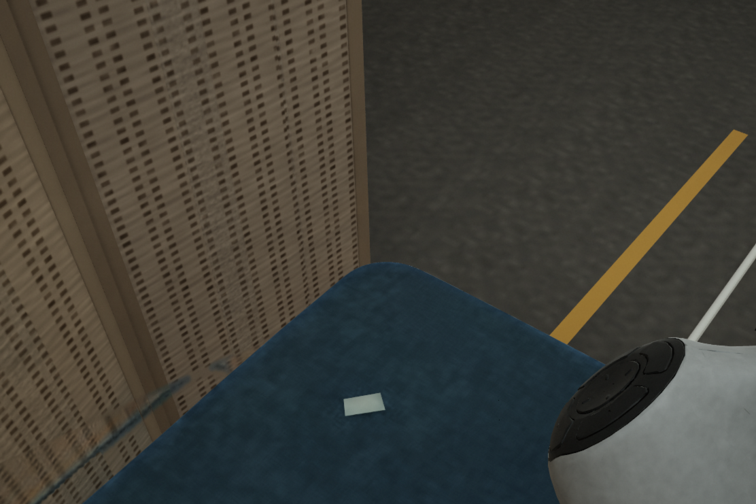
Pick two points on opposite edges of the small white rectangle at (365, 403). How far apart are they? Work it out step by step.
Real size: about 3.5 cm
Opposite edges: (344, 407), (382, 401)
Size in the image = sqrt((382 - 344)^2 + (407 - 401)^2) = 38 px
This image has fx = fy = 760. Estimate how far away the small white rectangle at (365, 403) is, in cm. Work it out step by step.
Distance from the camera = focal length * real size / size in the image = 760 * 3.5 / 38 = 70.0 cm
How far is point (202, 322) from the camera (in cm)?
123.4
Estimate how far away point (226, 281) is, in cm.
122.7
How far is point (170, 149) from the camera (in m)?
1.007
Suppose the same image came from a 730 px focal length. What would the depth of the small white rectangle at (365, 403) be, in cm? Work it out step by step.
Distance from the camera = focal length * real size / size in the image = 730 * 3.5 / 38 = 67.2 cm
